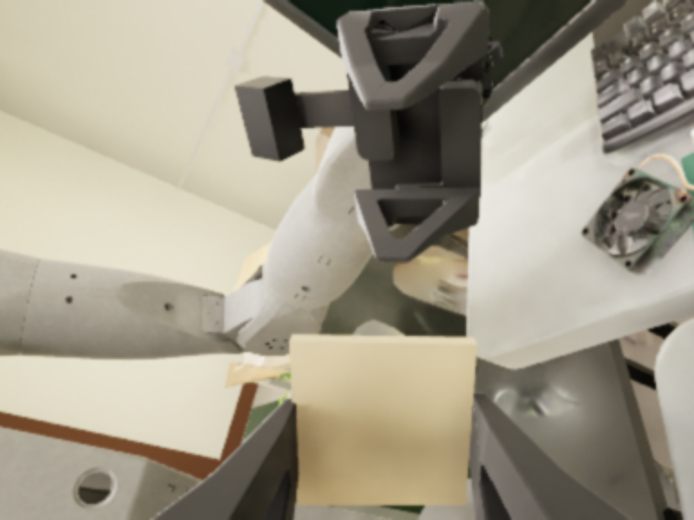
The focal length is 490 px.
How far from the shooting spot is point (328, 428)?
10.8cm

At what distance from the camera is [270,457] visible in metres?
0.084

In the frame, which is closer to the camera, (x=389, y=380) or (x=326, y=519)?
(x=389, y=380)

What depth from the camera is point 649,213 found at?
0.380 metres

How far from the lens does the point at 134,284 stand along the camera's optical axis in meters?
0.610

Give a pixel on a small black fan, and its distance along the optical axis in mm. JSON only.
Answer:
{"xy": [626, 237], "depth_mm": 394}

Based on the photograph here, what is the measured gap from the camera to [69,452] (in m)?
0.430

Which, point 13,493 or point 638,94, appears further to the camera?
point 638,94

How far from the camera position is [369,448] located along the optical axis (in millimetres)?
108

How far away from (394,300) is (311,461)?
0.841 meters

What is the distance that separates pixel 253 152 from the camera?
298 millimetres

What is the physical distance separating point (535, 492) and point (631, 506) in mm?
683

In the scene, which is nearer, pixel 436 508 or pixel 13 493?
pixel 13 493

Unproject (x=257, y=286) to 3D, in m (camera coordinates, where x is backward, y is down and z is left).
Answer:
(-0.649, 0.035, 0.117)

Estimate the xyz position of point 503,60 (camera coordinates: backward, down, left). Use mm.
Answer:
(-477, -200, -157)

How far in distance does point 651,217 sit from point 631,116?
0.340 feet

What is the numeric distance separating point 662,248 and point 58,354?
629mm

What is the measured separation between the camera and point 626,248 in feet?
1.294
